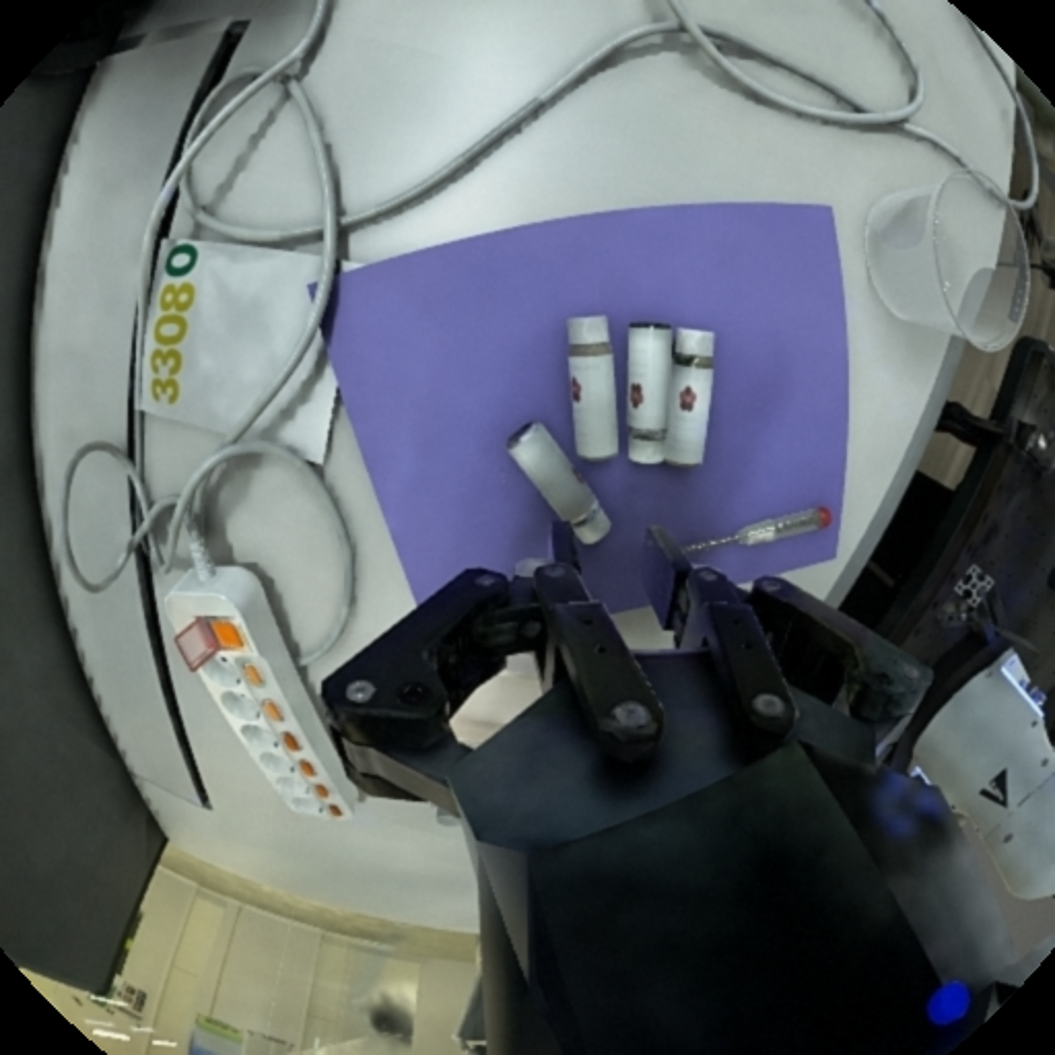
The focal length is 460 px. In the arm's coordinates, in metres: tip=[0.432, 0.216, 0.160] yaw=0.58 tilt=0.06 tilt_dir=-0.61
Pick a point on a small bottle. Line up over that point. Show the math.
Small bottle: at (594, 402)
Spot straight below the gripper: (571, 453)
Offset right in the image ≈ 0.008 m
Offset up in the image ≈ 0.036 m
Image right, in the arm's axes = (cos(yaw), sin(yaw)) = (cos(0.58), sin(0.58)) = (0.836, 0.548)
Image up, in the arm's axes = (-sin(yaw), cos(yaw)) = (-0.548, 0.836)
Move = offset right · image right + offset up · image up = 0.008 · (0.836, 0.548) + 0.036 · (-0.548, 0.836) = (-0.013, 0.034) m
Goal = tip + move = (0.432, 0.216) + (-0.013, 0.034) = (0.419, 0.250) m
Distance to move = √((-0.013)² + 0.034²) = 0.036 m
Lined up before the move (within 0.02 m)? 0.036 ≥ 0.02, so no
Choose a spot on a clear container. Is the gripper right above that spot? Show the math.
Clear container: at (920, 266)
Spot straight below the gripper: (571, 453)
Offset right in the image ≈ 0.189 m
Offset up in the image ≈ 0.146 m
Image right, in the arm's axes = (cos(yaw), sin(yaw)) = (cos(0.58), sin(0.58)) = (0.836, 0.548)
Image up, in the arm's axes = (-sin(yaw), cos(yaw)) = (-0.548, 0.836)
Move = offset right · image right + offset up · image up = 0.189 · (0.836, 0.548) + 0.146 · (-0.548, 0.836) = (0.078, 0.226) m
Goal = tip + move = (0.432, 0.216) + (0.078, 0.226) = (0.510, 0.442) m
Distance to move = √(0.078² + 0.226²) = 0.239 m
Lined up (within 0.02 m)? 0.239 ≥ 0.02, so no
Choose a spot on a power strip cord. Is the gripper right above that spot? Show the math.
Power strip cord: at (328, 229)
Spot straight below the gripper: (571, 453)
Offset right in the image ≈ -0.136 m
Offset up in the image ≈ 0.131 m
Image right, in the arm's axes = (cos(yaw), sin(yaw)) = (cos(0.58), sin(0.58)) = (0.836, 0.548)
Image up, in the arm's axes = (-sin(yaw), cos(yaw)) = (-0.548, 0.836)
Move = offset right · image right + offset up · image up = -0.136 · (0.836, 0.548) + 0.131 · (-0.548, 0.836) = (-0.185, 0.035) m
Goal = tip + move = (0.432, 0.216) + (-0.185, 0.035) = (0.247, 0.251) m
Distance to move = √((-0.185)² + 0.035²) = 0.188 m
Lined up (within 0.02 m)? 0.188 ≥ 0.02, so no
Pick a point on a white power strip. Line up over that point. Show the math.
White power strip: at (277, 722)
Spot straight below the gripper: (571, 453)
Offset right in the image ≈ -0.224 m
Offset up in the image ≈ -0.211 m
Image right, in the arm's axes = (cos(yaw), sin(yaw)) = (cos(0.58), sin(0.58)) = (0.836, 0.548)
Image up, in the arm's axes = (-sin(yaw), cos(yaw)) = (-0.548, 0.836)
Move = offset right · image right + offset up · image up = -0.224 · (0.836, 0.548) + (-0.211) · (-0.548, 0.836) = (-0.072, -0.299) m
Goal = tip + move = (0.432, 0.216) + (-0.072, -0.299) = (0.360, -0.083) m
Distance to move = √((-0.072)² + (-0.299)²) = 0.308 m
Lined up before the move (within 0.02 m)? 0.308 ≥ 0.02, so no
